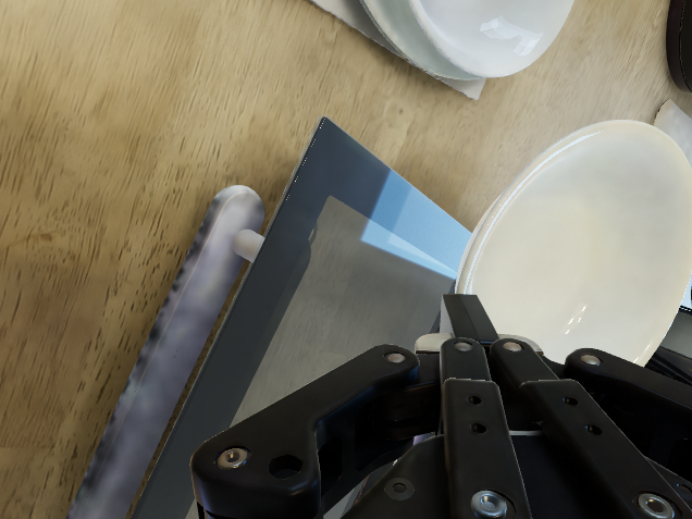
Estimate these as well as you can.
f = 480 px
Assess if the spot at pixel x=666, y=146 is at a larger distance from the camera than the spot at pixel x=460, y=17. nope
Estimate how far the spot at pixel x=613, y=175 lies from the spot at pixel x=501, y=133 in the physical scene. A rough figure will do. 6 inches
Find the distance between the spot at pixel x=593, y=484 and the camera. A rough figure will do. 3 inches
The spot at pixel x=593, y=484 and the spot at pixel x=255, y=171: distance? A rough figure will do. 9 inches
